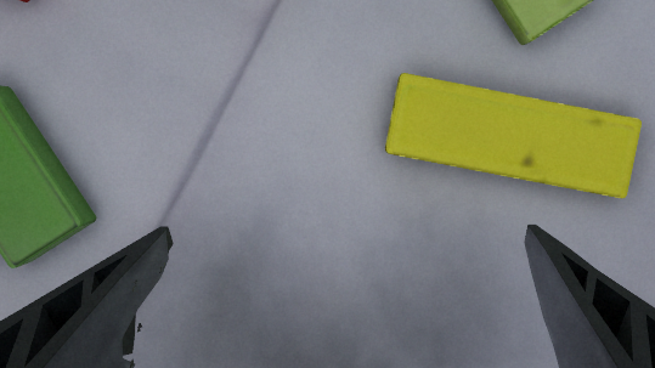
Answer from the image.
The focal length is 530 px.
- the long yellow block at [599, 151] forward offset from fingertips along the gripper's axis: 8.7 centimeters
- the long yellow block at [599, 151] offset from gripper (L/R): right: 8.5 centimeters
